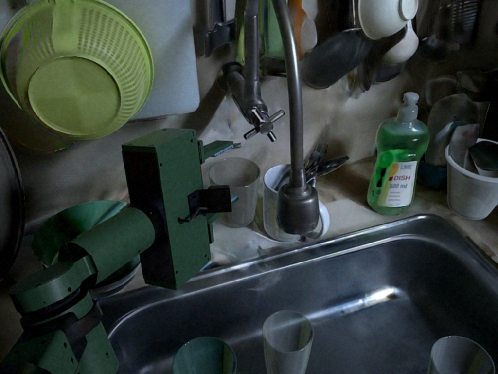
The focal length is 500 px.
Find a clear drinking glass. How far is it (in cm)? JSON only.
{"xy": [292, 350], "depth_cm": 75.1}
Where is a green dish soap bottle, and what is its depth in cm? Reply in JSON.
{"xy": [396, 161], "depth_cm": 78.5}
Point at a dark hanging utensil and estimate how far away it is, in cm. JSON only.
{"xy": [221, 29], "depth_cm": 68.1}
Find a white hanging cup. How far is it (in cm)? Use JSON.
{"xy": [382, 20], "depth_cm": 69.4}
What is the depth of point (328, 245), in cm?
79.8
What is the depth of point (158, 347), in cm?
75.6
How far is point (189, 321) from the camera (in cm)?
75.0
